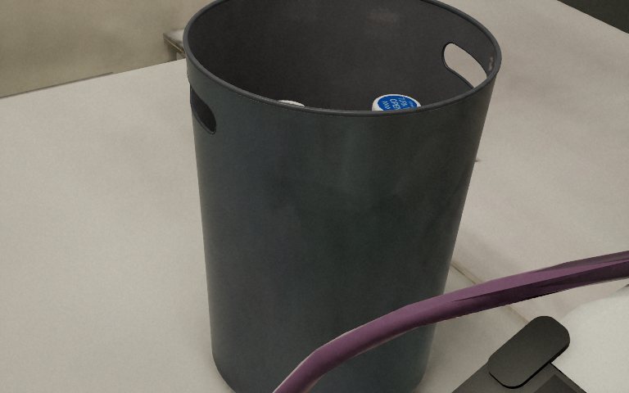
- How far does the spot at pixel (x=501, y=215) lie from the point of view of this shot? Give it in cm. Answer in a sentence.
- The spot at pixel (x=501, y=215) sits 90.5 cm from the camera.
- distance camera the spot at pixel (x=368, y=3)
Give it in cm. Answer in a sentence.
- Measured from the camera, the spot at pixel (x=368, y=3) is 70.2 cm away.
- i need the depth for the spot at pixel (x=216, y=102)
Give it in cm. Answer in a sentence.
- The depth of the spot at pixel (x=216, y=102) is 57.4 cm.
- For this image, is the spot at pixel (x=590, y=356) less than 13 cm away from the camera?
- nope
